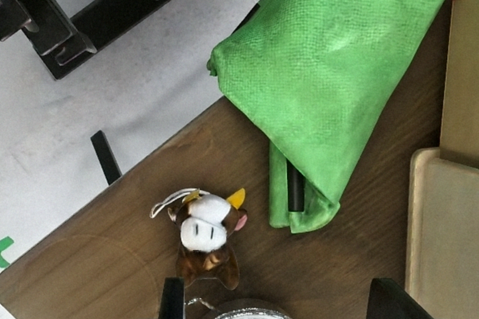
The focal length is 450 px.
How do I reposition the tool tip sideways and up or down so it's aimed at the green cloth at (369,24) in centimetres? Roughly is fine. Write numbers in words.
Eight centimetres right, then eleven centimetres up.
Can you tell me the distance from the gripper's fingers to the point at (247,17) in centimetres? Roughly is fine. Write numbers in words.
Twenty-five centimetres.
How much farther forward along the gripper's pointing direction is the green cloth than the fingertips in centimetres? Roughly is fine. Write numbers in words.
Fourteen centimetres.
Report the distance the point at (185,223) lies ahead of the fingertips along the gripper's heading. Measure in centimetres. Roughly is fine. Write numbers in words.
Twelve centimetres.
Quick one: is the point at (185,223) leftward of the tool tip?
Yes.
